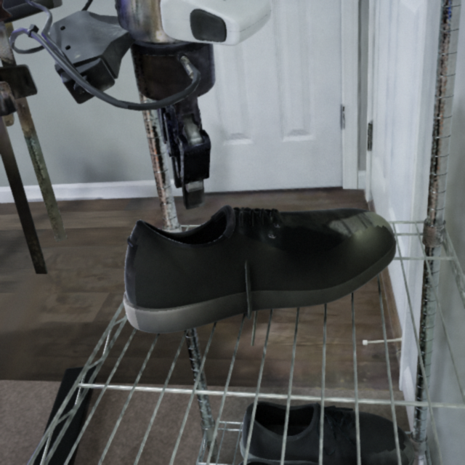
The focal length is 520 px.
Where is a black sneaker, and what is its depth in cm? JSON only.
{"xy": [257, 264], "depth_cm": 56.1}
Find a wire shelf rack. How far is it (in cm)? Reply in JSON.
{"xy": [437, 198], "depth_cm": 68.6}
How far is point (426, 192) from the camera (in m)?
0.924
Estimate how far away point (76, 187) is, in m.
2.402
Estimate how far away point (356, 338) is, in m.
1.395
